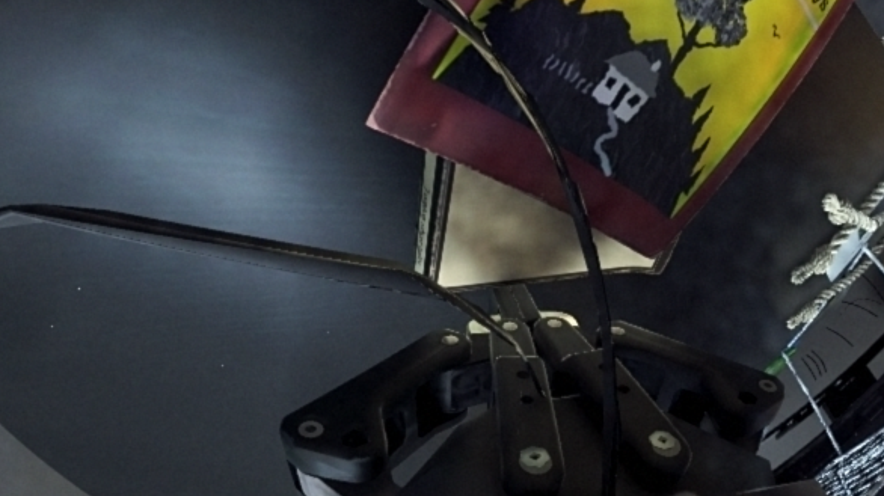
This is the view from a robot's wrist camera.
Only counting the approach direction, pixel (831,213) is forward of the fingertip plane by 5.3 cm.
Only counting the approach direction, pixel (159,475) is forward of the fingertip plane by 3.9 cm.
Only counting the approach direction, pixel (128,475) is forward of the fingertip plane by 3.3 cm.
The end effector points straight at pixel (128,475) after shifting 27.0 cm to the left and 18.3 cm down.
Taken left-right from the claw, pixel (831,213) is located 26.3 cm to the right.
Taken left-right from the claw, pixel (159,475) is located 24.0 cm to the left.
For the arm to point straight at pixel (831,213), its up/down shift in the gripper's own frame is 3.0 cm up.
